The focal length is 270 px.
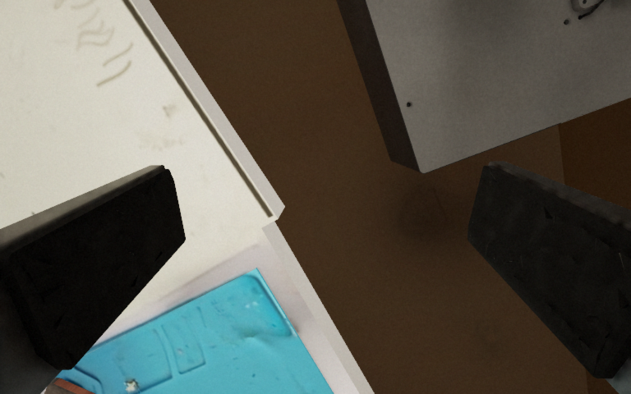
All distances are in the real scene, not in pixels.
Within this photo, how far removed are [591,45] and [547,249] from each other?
2.355ft

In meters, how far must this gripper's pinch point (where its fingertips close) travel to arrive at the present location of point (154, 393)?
0.223

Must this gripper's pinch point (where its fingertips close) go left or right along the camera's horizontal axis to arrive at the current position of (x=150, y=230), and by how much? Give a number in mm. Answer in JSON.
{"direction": "left", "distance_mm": 44}

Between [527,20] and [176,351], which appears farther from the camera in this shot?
[527,20]

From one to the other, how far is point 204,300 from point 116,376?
97 millimetres

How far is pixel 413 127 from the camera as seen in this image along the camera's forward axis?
1.815 ft

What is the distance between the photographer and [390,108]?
61.0cm

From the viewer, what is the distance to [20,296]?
0.040 meters

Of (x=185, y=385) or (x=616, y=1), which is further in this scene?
(x=616, y=1)

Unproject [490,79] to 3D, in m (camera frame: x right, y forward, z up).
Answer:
(0.338, 0.528, 0.228)

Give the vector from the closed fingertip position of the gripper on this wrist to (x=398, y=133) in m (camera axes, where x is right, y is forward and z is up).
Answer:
(0.187, 0.545, 0.149)

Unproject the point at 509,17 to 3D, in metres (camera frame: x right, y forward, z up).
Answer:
(0.359, 0.503, 0.332)

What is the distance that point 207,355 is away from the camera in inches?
7.55

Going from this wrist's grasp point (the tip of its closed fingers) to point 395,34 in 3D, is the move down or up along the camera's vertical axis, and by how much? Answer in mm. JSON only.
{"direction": "up", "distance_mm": 310}

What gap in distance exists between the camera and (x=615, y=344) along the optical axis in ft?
0.135

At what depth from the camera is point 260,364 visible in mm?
192

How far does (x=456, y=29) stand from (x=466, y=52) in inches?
1.75

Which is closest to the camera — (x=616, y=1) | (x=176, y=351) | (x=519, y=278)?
(x=519, y=278)

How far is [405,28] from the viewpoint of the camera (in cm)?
51.4

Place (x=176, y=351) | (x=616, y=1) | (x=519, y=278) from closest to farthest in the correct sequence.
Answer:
(x=519, y=278)
(x=176, y=351)
(x=616, y=1)

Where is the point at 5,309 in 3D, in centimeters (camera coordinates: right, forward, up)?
(-4.5, 3.9, -1.6)

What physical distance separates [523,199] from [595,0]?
2.312 feet

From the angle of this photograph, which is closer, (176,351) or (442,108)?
(176,351)

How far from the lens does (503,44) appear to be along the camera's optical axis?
1.685ft

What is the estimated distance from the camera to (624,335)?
0.131ft

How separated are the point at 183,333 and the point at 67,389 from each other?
99mm

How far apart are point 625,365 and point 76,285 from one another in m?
0.090
